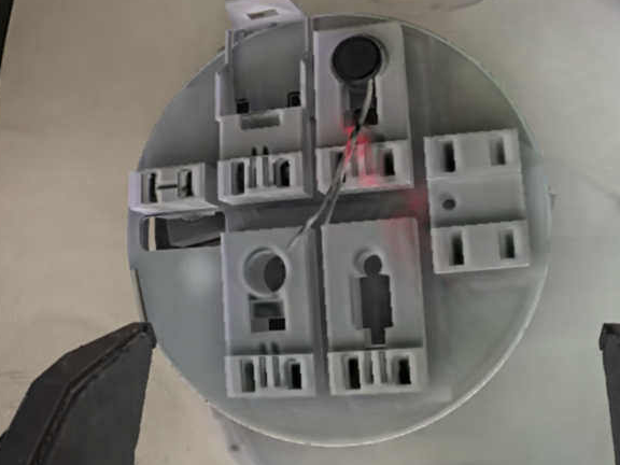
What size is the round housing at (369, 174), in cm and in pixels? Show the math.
True size: about 10.5 cm
Edge pixels: (233, 419), (445, 38)
Apparent size = sqrt((445 - 233)^2 + (419 - 38)^2) = 436 px
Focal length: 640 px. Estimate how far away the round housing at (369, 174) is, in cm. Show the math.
Depth = focal length * true size / apparent size = 640 * 10.5 / 436 = 15.4 cm
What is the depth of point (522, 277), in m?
0.139
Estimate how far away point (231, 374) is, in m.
0.135
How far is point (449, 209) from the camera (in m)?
0.142
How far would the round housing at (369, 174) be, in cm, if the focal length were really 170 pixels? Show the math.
Depth = focal length * true size / apparent size = 170 * 10.5 / 436 = 4.1 cm
